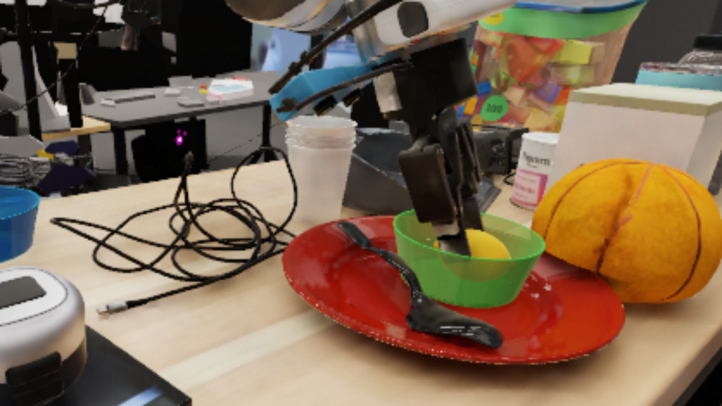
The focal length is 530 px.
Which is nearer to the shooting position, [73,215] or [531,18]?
[73,215]

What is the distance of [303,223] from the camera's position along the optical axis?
606 mm

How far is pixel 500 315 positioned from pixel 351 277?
4.78 inches

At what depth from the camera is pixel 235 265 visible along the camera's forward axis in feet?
1.581

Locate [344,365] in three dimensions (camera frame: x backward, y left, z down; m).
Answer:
(-0.358, 0.014, 0.110)

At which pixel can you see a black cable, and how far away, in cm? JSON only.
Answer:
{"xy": [253, 227], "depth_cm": 53.2}

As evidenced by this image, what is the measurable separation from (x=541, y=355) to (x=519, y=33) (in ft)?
2.798

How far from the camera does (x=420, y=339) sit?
1.191 ft

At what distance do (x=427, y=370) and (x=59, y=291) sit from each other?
24.9 centimetres

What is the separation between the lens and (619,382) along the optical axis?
0.387 meters

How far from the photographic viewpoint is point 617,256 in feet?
1.514

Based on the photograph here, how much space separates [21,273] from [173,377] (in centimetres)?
14.3

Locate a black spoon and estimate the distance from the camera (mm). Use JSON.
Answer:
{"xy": [477, 330], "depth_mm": 362}

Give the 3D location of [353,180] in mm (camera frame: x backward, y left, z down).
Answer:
(-656, 16, -26)

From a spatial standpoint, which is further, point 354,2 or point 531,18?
point 531,18

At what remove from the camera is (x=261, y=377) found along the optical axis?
0.331m

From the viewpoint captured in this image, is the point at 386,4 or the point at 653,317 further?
the point at 653,317

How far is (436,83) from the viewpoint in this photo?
421 millimetres

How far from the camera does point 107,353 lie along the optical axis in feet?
0.794
